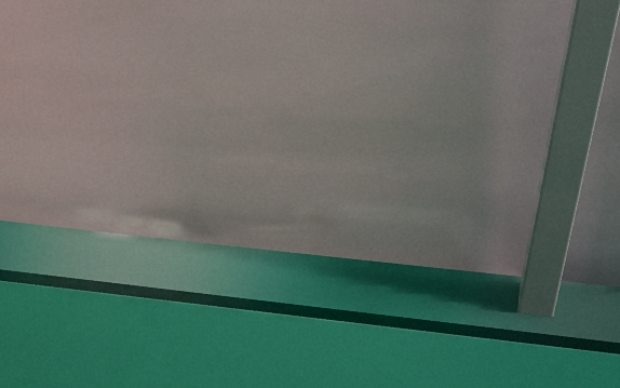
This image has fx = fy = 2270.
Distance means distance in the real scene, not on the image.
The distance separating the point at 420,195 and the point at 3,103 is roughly 0.34 m.
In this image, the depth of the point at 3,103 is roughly 1.79 m.
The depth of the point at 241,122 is 1.78 m.
